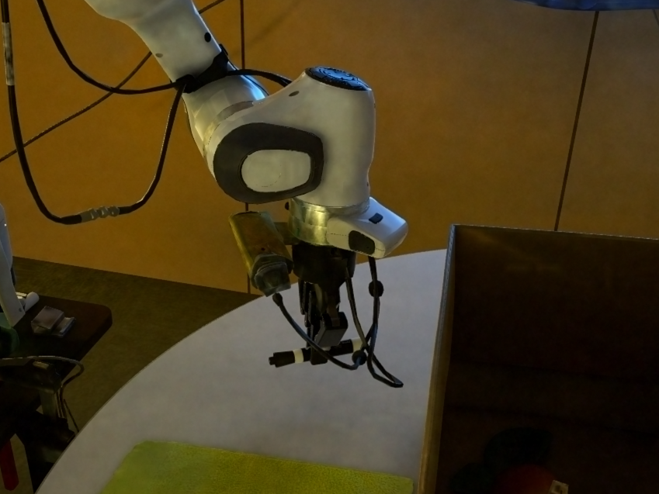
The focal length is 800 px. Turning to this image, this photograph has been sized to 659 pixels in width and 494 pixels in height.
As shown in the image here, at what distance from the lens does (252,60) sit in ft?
7.228

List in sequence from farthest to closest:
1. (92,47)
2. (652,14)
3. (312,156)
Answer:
(92,47) → (652,14) → (312,156)

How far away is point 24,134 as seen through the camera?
8.186 feet

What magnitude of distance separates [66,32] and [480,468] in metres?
1.895

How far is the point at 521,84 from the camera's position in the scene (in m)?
2.056

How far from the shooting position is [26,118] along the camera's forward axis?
246.6 cm

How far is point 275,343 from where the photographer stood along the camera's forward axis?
3.618ft

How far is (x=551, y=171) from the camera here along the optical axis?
2141mm

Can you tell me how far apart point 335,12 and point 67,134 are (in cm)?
93.2

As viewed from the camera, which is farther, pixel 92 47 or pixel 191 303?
pixel 191 303

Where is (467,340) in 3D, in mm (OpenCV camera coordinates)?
(160, 109, 924)

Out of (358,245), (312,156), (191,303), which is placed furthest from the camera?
(191,303)

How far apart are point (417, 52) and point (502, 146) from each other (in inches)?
13.26

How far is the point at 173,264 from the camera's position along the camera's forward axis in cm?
258.7

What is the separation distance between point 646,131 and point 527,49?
0.368 meters

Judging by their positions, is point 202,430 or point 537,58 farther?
point 537,58

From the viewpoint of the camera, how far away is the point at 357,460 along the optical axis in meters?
0.907

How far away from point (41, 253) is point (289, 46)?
3.804 ft

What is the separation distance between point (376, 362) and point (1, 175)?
2.085m

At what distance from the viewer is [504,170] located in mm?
2172

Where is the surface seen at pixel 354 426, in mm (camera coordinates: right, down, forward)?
(30, 216, 956)

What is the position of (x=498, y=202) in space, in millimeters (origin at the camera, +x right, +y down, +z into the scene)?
(468, -124, 2218)

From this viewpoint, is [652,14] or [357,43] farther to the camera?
[357,43]
